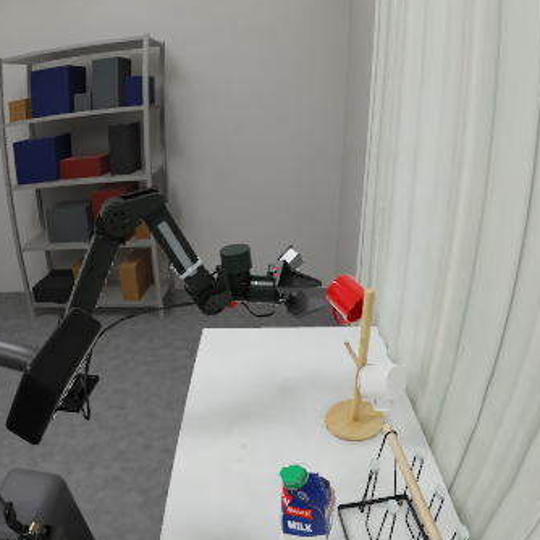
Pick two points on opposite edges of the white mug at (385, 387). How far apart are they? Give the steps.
Real size ≈ 8.8 cm
Edge pixels: (359, 387), (405, 387)
Size in pixels = 405 - 359 = 46 px
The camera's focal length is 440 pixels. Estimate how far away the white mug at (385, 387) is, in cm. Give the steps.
Distance = focal length · real size / size in pixels = 440 · 8.8 / 46 = 84.2 cm
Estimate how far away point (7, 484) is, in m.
0.599
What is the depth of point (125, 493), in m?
1.512
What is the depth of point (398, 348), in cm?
110.9
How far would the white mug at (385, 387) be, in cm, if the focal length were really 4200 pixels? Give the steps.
Distance = focal length · real size / size in pixels = 4200 · 8.8 / 46 = 803.5 cm
